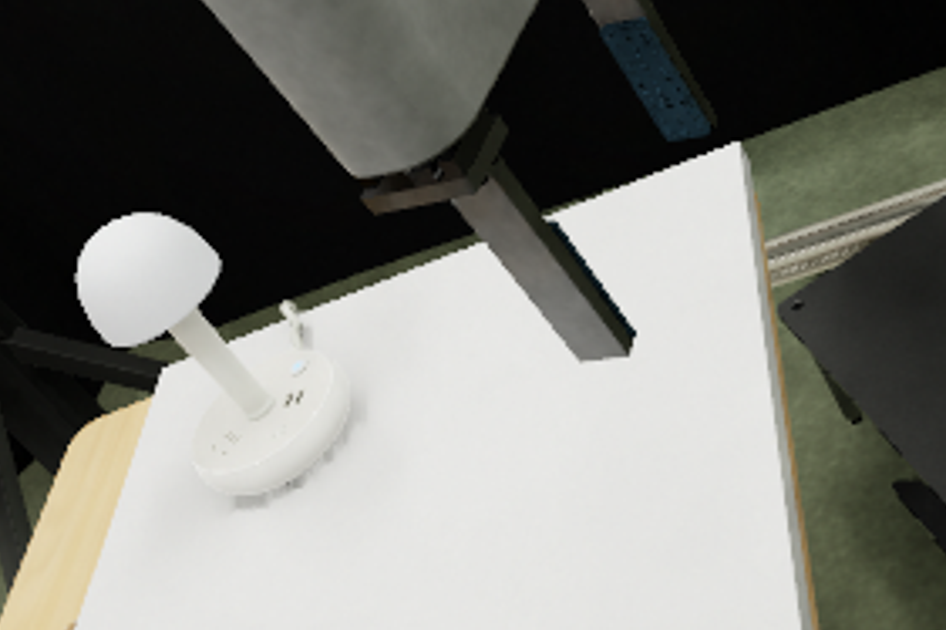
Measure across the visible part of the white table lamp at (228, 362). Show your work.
Physical size ≈ 20.5 cm
Edges: (124, 218), (306, 471)
Apparent size = √((306 - 124)² + (471 - 218)²) = 312 px
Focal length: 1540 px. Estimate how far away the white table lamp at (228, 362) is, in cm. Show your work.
Distance from the camera = focal length × physical size / apparent size = 1540 × 20.5 / 312 = 101.2 cm
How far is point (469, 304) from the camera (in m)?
1.107
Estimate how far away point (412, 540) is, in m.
0.939
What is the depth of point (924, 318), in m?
1.358
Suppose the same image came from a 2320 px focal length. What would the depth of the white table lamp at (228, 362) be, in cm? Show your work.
Distance from the camera = focal length × physical size / apparent size = 2320 × 20.5 / 312 = 152.4 cm
